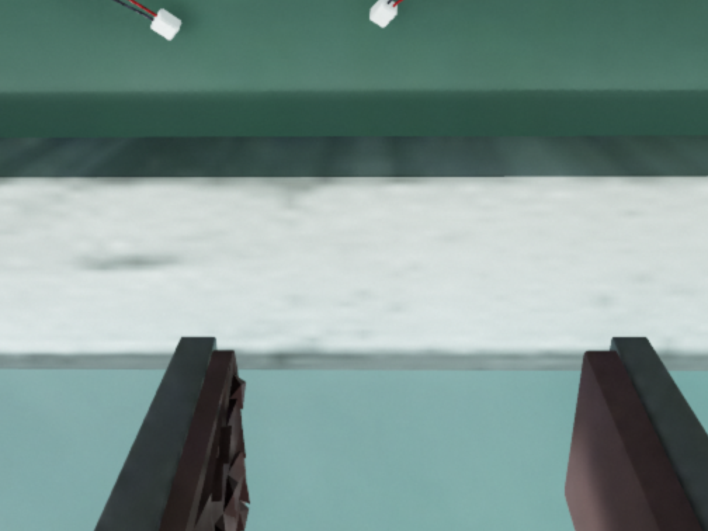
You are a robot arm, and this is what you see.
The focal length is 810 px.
How far is it from the spot at (176, 51) over to the spot at (389, 284)?
Options: 4.0cm | 10.7cm | 17.4cm | 6.5cm
6.5cm
distance from the spot at (423, 145) to the spot at (6, 326)?
Options: 4.7cm | 2.6cm | 8.7cm | 15.9cm
8.7cm
Camera-to-spot at (656, 38) range?
Options: 23.6cm | 15.9cm
15.9cm
